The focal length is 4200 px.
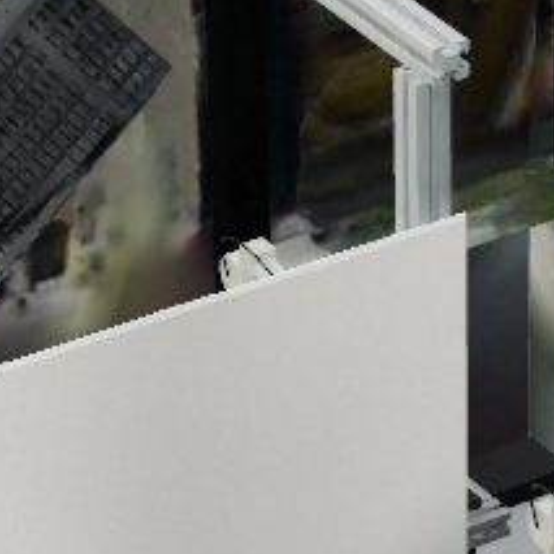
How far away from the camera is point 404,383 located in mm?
3046

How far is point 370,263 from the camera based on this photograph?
2979 mm

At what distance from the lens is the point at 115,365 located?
2.893m

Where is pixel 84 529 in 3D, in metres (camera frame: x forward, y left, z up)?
(2.942, 0.135, -0.177)

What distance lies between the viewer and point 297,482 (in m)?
3.031

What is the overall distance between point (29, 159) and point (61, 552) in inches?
51.60

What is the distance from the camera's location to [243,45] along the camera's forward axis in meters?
5.116

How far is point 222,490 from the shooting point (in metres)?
2.996

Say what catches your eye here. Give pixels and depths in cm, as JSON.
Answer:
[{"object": "computer keyboard", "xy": [58, 94], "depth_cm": 427.7}]

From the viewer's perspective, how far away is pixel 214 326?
9.600 ft

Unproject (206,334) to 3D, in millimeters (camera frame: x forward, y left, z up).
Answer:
(2925, 49, -40)

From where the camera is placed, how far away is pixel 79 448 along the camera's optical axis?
114.48 inches
